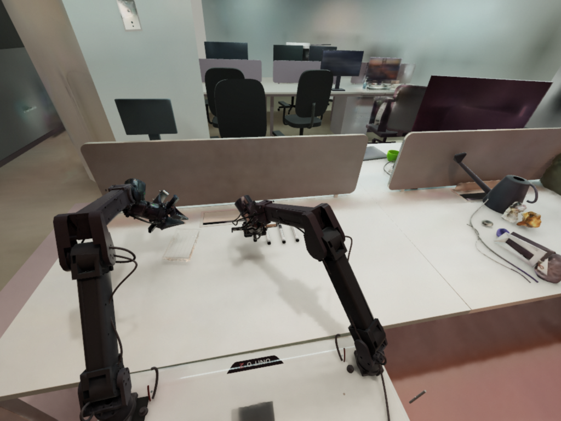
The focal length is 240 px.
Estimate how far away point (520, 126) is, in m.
1.368
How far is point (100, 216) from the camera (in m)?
0.481
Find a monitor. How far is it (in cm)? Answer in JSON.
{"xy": [159, 112], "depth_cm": 140.2}
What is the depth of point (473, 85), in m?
1.281
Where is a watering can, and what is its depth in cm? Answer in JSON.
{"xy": [514, 184], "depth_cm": 116.5}
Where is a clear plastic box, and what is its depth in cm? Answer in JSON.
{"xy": [184, 237], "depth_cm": 100.6}
